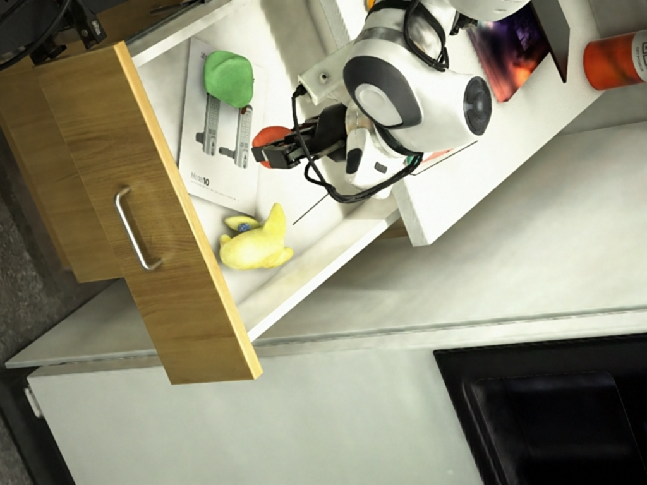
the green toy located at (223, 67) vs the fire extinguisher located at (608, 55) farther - The fire extinguisher.
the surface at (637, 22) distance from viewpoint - 9 ft.
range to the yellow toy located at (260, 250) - 7 ft.
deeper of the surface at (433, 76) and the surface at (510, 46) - The surface at (510, 46).
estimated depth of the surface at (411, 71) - 6 ft.
